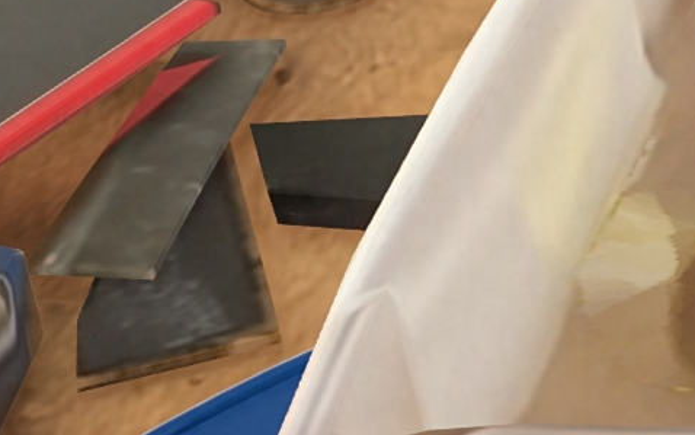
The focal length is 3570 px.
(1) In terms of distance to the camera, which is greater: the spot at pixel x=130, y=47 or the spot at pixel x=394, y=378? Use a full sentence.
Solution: Of the spot at pixel x=130, y=47 and the spot at pixel x=394, y=378, the more remote from the camera is the spot at pixel x=130, y=47.
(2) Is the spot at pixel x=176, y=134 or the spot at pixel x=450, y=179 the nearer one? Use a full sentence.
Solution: Between the spot at pixel x=176, y=134 and the spot at pixel x=450, y=179, the one that comes first in depth is the spot at pixel x=450, y=179.
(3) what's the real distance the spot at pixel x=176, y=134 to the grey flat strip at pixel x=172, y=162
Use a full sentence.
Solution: Going straight from the spot at pixel x=176, y=134 to the grey flat strip at pixel x=172, y=162 covers 13 mm.
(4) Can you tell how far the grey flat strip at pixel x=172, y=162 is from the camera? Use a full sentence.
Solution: The depth of the grey flat strip at pixel x=172, y=162 is 894 mm.
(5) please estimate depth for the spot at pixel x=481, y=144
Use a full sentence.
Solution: Relative to the camera, the spot at pixel x=481, y=144 sits at a depth of 780 mm.
